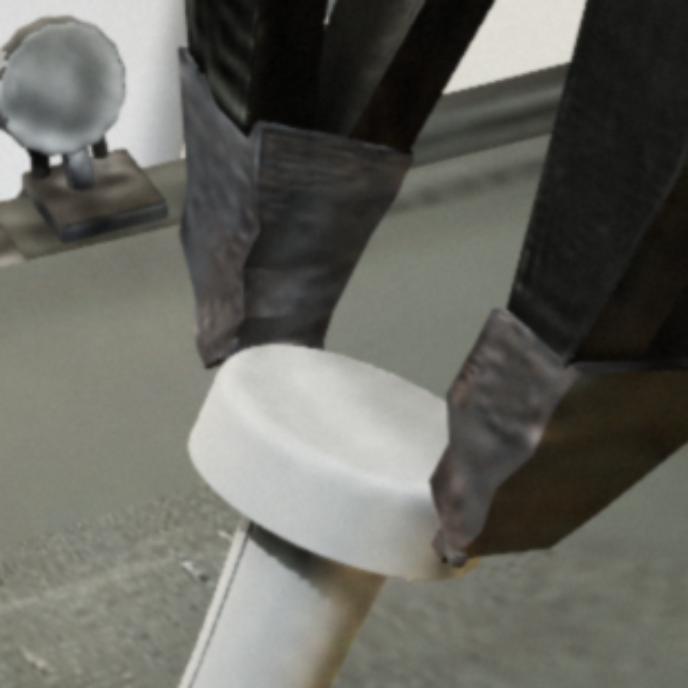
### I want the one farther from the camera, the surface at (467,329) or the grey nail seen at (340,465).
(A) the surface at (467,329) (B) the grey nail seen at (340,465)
A

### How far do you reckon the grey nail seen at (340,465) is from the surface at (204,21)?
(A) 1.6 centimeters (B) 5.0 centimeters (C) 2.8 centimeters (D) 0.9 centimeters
B

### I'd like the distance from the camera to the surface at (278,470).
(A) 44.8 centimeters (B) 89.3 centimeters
A

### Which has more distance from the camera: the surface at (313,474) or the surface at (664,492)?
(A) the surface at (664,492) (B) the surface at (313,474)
A

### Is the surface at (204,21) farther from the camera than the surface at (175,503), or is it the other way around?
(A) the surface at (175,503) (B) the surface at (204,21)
A

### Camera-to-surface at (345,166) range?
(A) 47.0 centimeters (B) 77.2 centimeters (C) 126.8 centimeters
A

